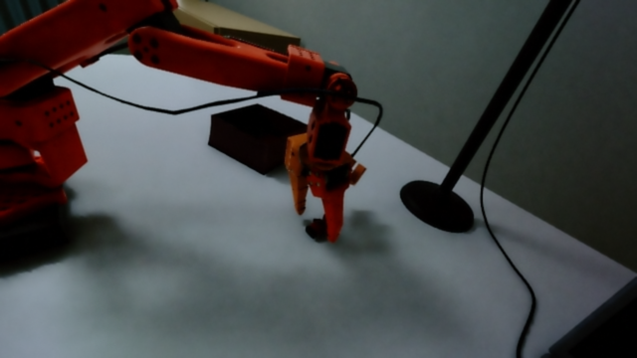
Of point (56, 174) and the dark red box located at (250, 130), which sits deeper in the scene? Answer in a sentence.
Of the pair point (56, 174) and the dark red box located at (250, 130), the one farther out is the dark red box located at (250, 130).
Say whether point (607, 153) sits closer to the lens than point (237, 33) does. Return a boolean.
True
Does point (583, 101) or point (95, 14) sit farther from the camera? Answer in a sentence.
Looking at point (583, 101) and point (95, 14), the one further back is point (583, 101).
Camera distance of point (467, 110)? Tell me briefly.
Looking through the camera, point (467, 110) is about 79.5 cm away.
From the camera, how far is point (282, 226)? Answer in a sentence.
From the viewpoint of this photo, point (282, 226) is 31.0 cm away.
